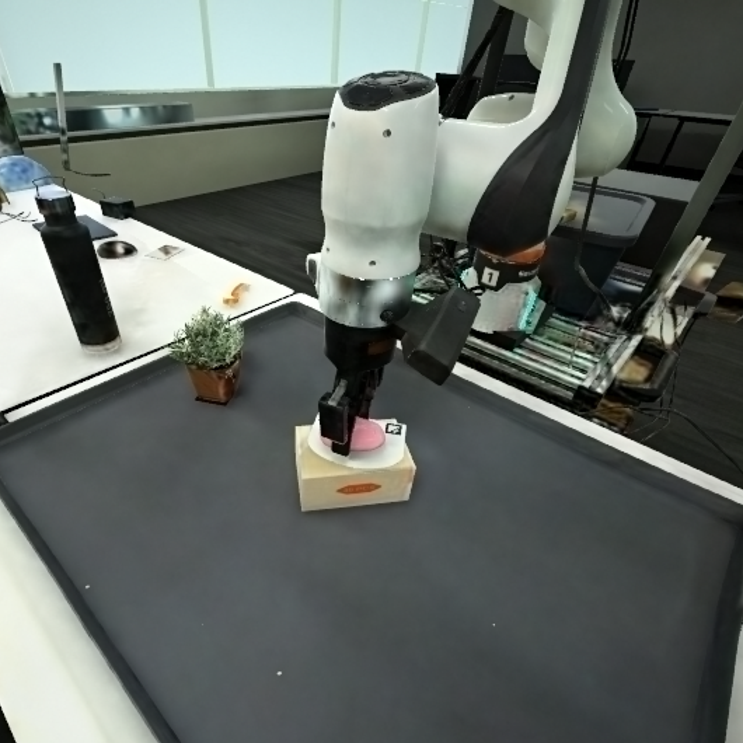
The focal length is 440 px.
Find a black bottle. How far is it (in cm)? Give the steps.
Pixel: (70, 278)
Endpoints: (58, 216), (108, 351)
Apparent size = sqrt((108 - 58)^2 + (351 - 216)^2) = 144 px
Real size ≈ 23.5 cm
Distance from the camera = focal length * real size / apparent size = 440 * 23.5 / 144 = 71.8 cm
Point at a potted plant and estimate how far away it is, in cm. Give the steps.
Pixel: (220, 383)
Endpoints: (190, 380), (243, 321)
Apparent size = sqrt((243 - 190)^2 + (380 - 321)^2) = 79 px
Real size ≈ 12.1 cm
Distance from the camera = focal length * real size / apparent size = 440 * 12.1 / 79 = 67.4 cm
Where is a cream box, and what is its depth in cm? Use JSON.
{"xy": [328, 487], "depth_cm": 51.3}
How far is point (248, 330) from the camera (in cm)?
86.3
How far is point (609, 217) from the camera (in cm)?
98.4
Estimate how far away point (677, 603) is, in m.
0.457
